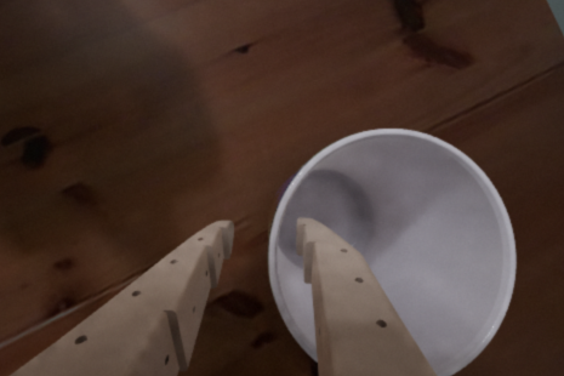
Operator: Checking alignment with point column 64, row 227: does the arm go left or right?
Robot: left
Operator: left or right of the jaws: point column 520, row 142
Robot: right
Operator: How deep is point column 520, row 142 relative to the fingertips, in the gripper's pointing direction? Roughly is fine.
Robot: around 0.12 metres
